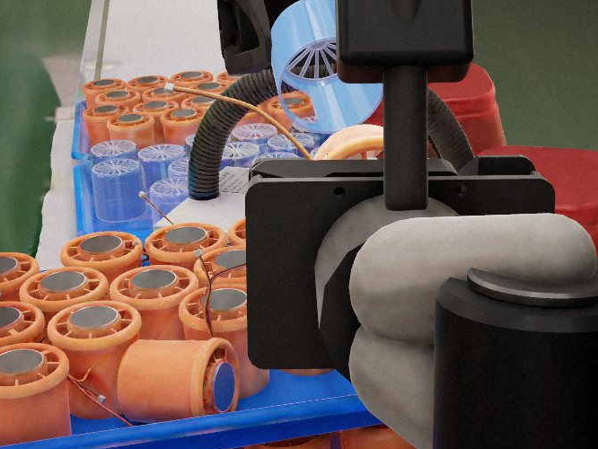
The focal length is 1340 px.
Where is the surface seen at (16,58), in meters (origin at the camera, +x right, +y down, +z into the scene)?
(-0.457, -0.268, 2.171)

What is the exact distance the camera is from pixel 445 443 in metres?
0.35

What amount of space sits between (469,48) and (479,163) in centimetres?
6.6

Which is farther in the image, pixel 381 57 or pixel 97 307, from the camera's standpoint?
pixel 97 307

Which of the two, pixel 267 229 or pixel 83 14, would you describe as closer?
pixel 267 229

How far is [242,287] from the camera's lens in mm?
857

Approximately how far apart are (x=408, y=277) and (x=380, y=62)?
7.8cm

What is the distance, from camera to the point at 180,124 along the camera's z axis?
1.59m

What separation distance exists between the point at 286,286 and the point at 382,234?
6.9cm

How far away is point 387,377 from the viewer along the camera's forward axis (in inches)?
15.03

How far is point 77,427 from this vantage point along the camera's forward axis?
0.81 metres

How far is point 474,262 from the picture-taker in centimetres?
35.0

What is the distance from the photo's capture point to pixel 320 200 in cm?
44.1

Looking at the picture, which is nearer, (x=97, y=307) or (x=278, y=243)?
(x=278, y=243)

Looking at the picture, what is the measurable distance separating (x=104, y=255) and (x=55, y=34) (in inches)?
57.55

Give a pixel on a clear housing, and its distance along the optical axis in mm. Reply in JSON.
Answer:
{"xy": [318, 23], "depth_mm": 693}

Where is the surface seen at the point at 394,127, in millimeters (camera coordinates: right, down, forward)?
(30, -30, 416)

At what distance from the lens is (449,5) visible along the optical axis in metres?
0.41
